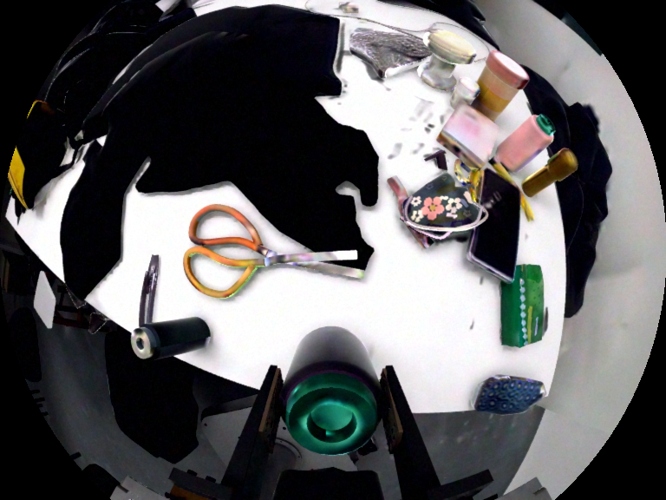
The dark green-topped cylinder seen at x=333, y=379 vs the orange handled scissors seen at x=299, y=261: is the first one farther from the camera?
nope
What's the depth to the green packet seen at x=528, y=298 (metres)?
0.215 metres
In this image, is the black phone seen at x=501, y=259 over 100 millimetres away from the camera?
yep
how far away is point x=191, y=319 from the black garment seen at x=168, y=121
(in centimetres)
33.6 centimetres
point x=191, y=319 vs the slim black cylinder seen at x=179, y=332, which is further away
point x=191, y=319
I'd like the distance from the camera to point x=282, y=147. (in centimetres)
26.4 centimetres
